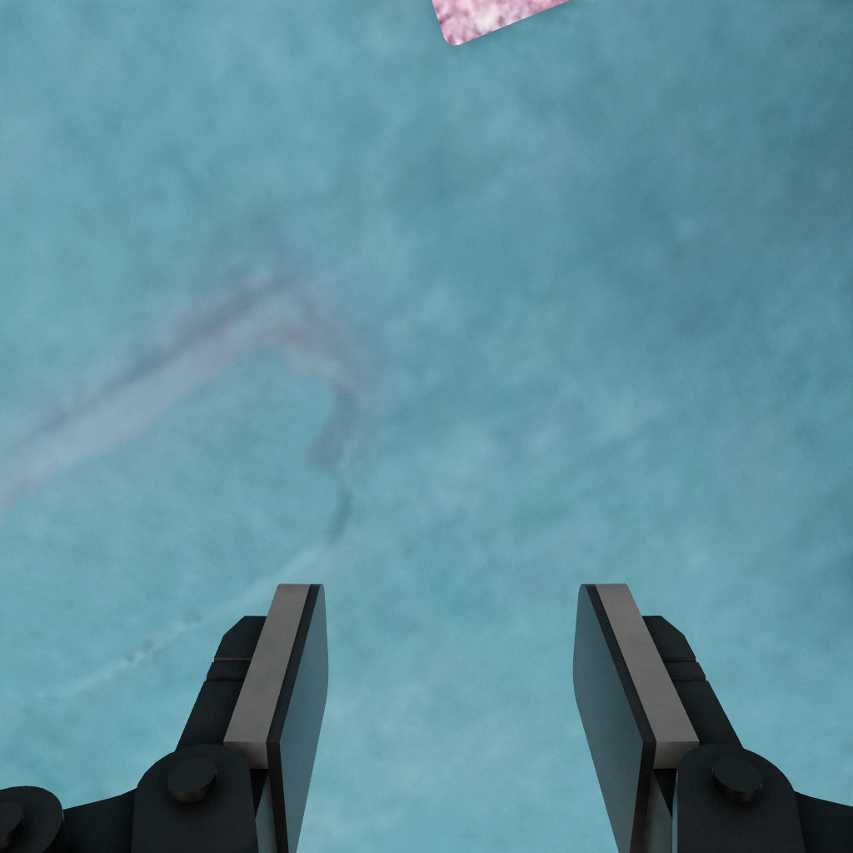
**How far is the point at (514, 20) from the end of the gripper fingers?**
around 17.9 cm

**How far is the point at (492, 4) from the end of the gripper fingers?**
around 18.1 cm

